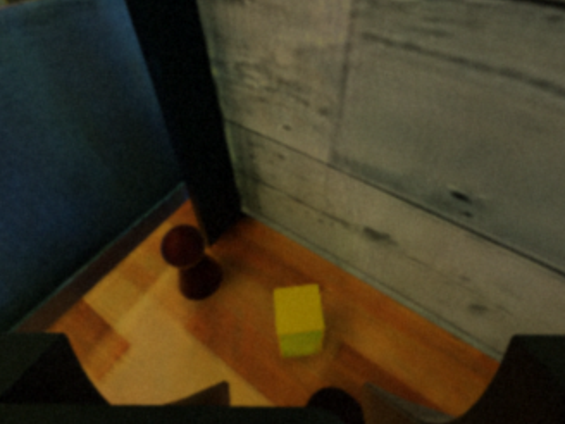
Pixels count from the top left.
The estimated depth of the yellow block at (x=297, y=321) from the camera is 21 cm.
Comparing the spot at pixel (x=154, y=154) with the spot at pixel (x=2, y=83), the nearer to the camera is the spot at pixel (x=2, y=83).
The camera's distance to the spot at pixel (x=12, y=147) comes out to 25 cm.
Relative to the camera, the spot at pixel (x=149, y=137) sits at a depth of 34 cm.
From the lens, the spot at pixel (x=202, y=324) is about 27 cm away.
